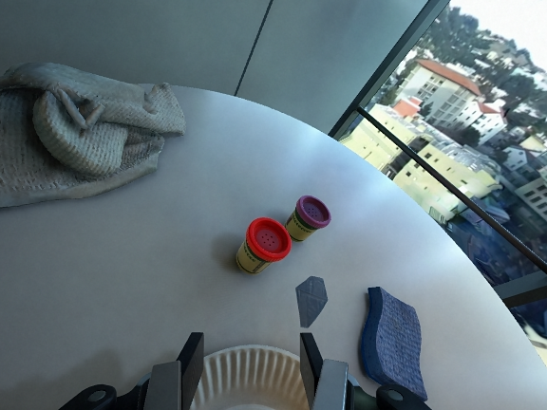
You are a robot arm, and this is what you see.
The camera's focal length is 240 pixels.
(1) nearer the camera? the blue kitchen sponge near [383, 345] or the gray cloth near [8, 163]
Solution: gray cloth
(2) The container near [257, 263]: more than 200 millimetres from the lens or not? Return a boolean.
Solution: True
(3) the depth at the point at [20, 395] in mm?
Solution: 141
(4) Find the distance between the point at [129, 274] and the camera. I need it in mm.
Solution: 213
(5) Which is the more distant of the point at [242, 320] and the point at [227, 11]?
Solution: point at [227, 11]
(6) Which is closer to the camera if you compare the point at [100, 65] and the point at [225, 65]?
Solution: point at [100, 65]
